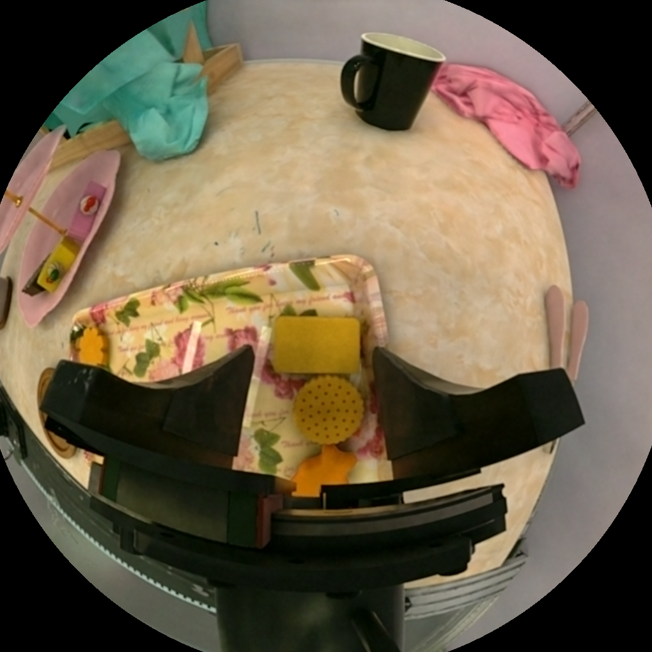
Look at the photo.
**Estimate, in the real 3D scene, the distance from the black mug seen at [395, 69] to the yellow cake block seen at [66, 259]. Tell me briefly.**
I get 38.8 cm.

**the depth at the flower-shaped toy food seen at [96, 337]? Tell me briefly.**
The camera is 14.8 cm from the flower-shaped toy food seen at [96, 337].

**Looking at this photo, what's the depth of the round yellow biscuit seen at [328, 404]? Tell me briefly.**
Maybe 14.9 cm.

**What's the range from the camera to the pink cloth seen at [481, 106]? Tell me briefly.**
It's about 20.1 cm away.

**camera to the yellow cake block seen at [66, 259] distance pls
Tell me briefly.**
The yellow cake block seen at [66, 259] sits about 14.6 cm away.

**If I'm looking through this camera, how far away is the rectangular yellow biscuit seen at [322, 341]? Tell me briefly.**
15.6 cm.

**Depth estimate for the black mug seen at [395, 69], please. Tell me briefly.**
12.0 cm, roughly.

